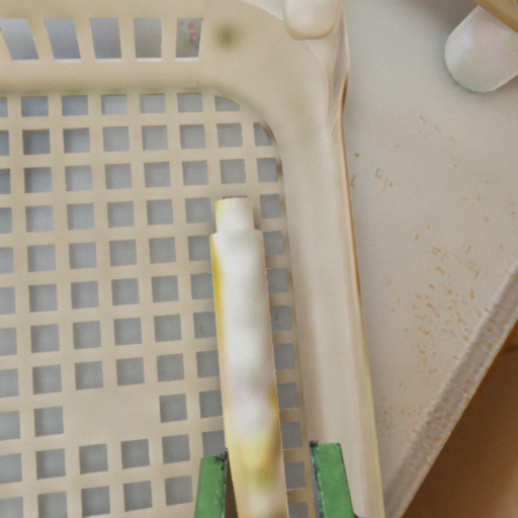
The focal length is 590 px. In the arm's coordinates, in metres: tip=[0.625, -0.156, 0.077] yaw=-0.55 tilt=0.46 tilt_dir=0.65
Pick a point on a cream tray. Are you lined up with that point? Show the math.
Cream tray: pixel (261, 76)
Going straight down, the gripper lands at: (250, 452)
Gap right in the picture: about 0.018 m
Gap up in the picture: about 0.132 m
Picture right, in the arm's axes = (cos(yaw), sin(yaw)) = (cos(-0.55), sin(-0.55)) = (0.853, -0.523)
Picture up, in the arm's axes = (-sin(yaw), cos(yaw)) = (0.523, 0.853)
Move = gap right * picture right + gap up * picture up = 0.018 * (0.853, -0.523) + 0.132 * (0.523, 0.853) = (0.084, 0.103) m
Target = tip + move = (0.625, -0.156) + (0.084, 0.103) = (0.709, -0.053) m
Distance to move = sqrt(0.084^2 + 0.103^2) = 0.133 m
Lined up (within 0.02 m)? 0.133 >= 0.02, so no
